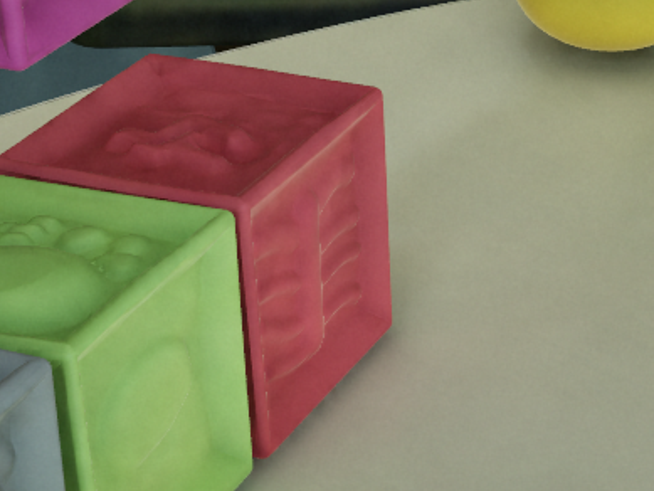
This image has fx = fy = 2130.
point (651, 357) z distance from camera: 423 millimetres
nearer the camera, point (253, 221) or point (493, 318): Point (253, 221)
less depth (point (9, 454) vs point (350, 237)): Point (9, 454)
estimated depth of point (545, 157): 515 millimetres
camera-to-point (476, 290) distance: 453 millimetres
